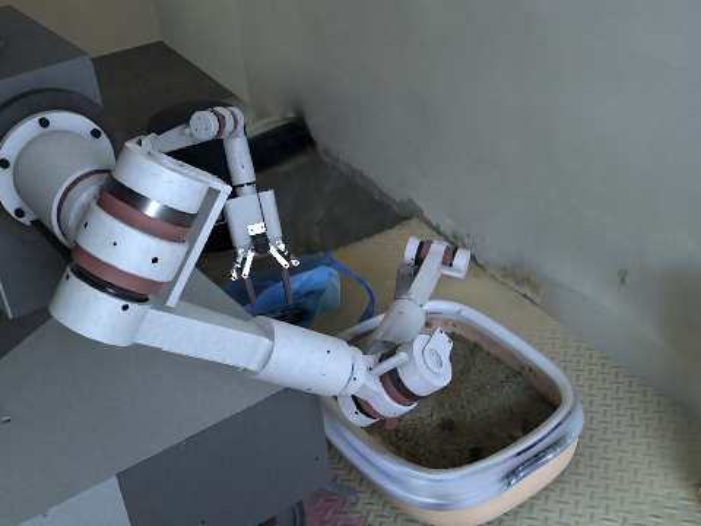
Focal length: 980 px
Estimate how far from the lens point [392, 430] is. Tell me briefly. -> Approximately 5.6 feet.
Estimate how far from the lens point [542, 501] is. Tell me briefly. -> Approximately 5.1 feet.
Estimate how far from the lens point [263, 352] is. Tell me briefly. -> Approximately 3.3 feet.
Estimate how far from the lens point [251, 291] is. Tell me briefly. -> Approximately 5.5 feet.
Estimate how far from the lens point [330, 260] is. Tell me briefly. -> Approximately 6.2 feet.
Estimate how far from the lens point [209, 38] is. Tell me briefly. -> Approximately 10.5 feet.
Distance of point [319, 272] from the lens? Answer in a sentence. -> Its depth is about 7.0 feet.
